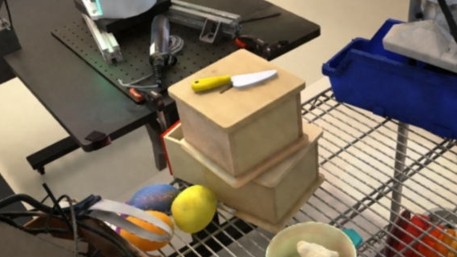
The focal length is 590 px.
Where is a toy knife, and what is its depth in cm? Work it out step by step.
Position in the image: (238, 82)
Edges: (190, 86), (274, 77)
Size in the image = √((274 − 190)² + (86 − 77)²) = 84 px
True size ≈ 12.1 cm
Depth = focal length × true size ÷ size in the image = 590 × 12.1 ÷ 84 = 85.0 cm
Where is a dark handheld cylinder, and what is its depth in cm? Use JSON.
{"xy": [158, 44], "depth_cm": 126.1}
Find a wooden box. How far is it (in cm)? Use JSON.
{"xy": [211, 127], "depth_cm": 83.7}
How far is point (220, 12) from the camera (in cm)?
132.4
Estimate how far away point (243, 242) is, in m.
1.885
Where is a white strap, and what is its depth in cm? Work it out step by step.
Position in the image: (111, 208)
Edges: (93, 204), (172, 236)
Size in the image = √((172 − 93)² + (236 − 204)²) = 85 px
True size ≈ 10.0 cm
Depth = focal length × true size ÷ size in the image = 590 × 10.0 ÷ 85 = 69.4 cm
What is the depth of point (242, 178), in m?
0.856
